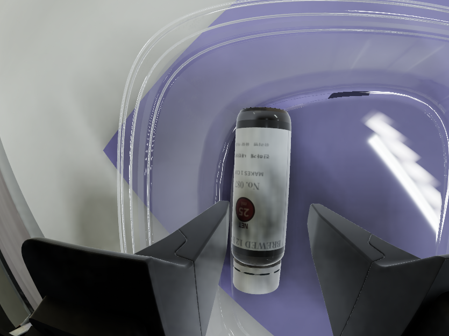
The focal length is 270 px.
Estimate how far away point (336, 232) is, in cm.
7.9
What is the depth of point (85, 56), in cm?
15.5
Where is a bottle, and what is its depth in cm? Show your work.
Position in the image: (266, 124)
Opposite edges: (258, 266), (264, 107)
Size in the image = √((264 − 258)² + (266 − 107)²) = 159 px
Real size ≈ 6.5 cm
Distance = focal length × real size ÷ size in the image = 270 × 6.5 ÷ 159 = 11.0 cm
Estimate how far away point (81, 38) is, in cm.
15.6
